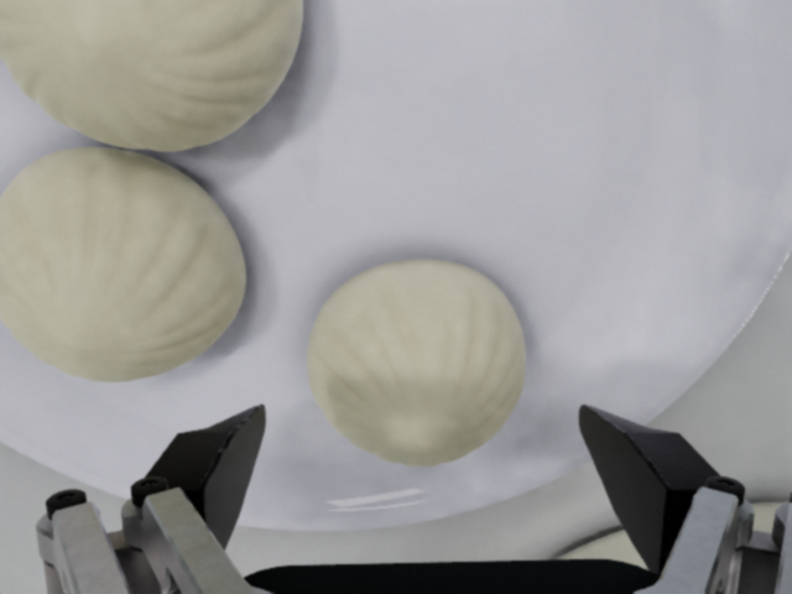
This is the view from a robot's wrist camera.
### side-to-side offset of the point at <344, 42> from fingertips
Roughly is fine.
left: 0.02 metres

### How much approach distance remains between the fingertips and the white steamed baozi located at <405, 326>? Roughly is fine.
0.02 metres

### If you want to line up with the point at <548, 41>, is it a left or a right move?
right

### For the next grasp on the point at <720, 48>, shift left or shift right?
right

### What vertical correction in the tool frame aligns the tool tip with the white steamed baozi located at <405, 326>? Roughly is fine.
up: 0.02 metres

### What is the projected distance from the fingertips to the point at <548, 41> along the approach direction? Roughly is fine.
0.02 metres

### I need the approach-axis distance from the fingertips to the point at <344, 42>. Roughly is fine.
0.02 metres

